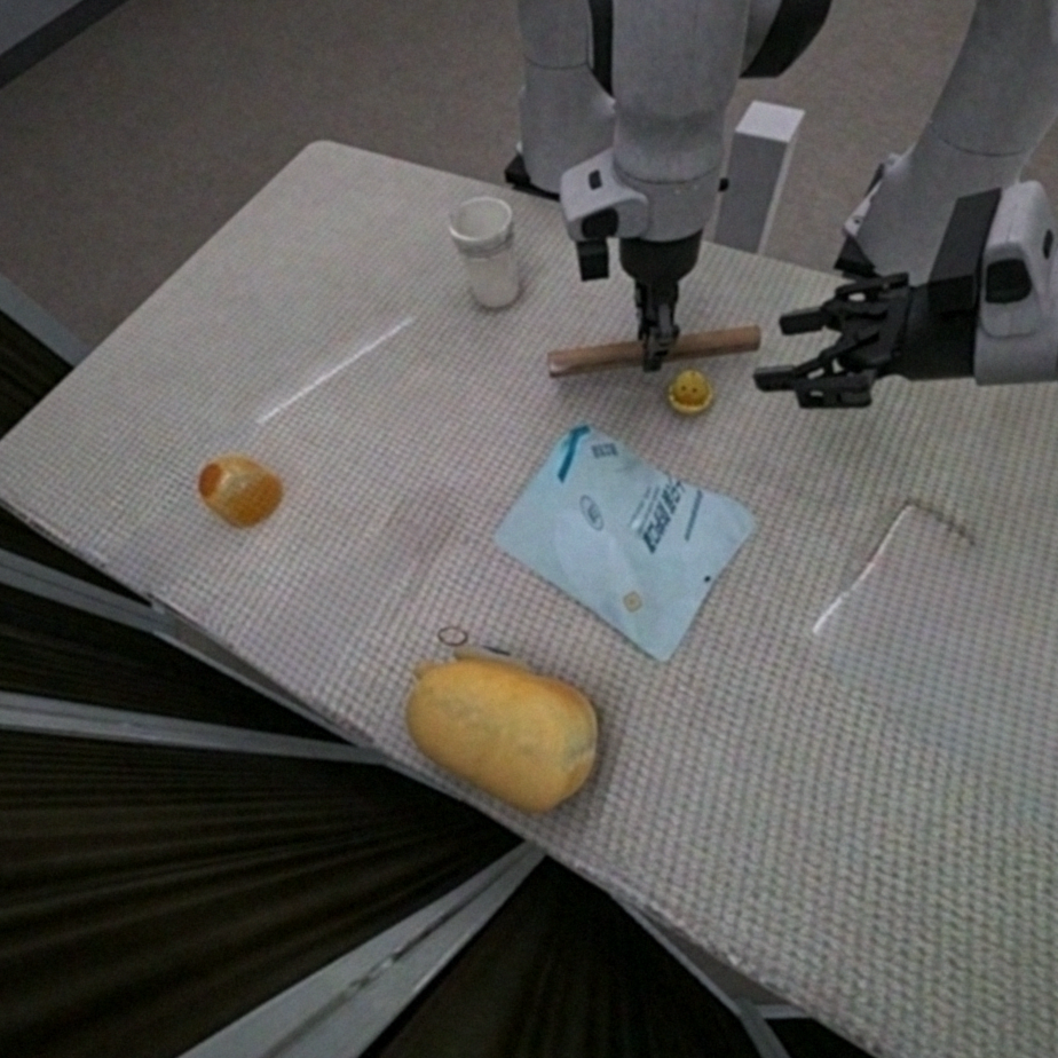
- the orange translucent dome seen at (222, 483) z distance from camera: 563mm.
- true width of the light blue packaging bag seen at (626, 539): 227mm.
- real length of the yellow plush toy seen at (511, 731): 167mm.
